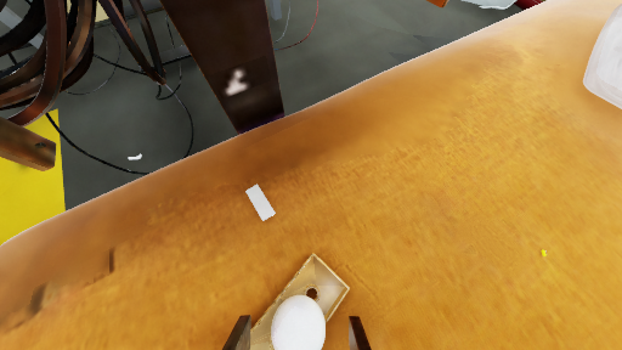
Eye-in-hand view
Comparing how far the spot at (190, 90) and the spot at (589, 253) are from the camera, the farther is the spot at (190, 90).
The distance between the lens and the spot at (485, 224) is 18.0 cm.
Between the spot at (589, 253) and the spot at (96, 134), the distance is 128.1 cm.
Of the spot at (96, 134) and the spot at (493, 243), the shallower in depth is the spot at (493, 243).
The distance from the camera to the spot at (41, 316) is 14.7 cm.
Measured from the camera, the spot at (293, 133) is 23.3 cm away.
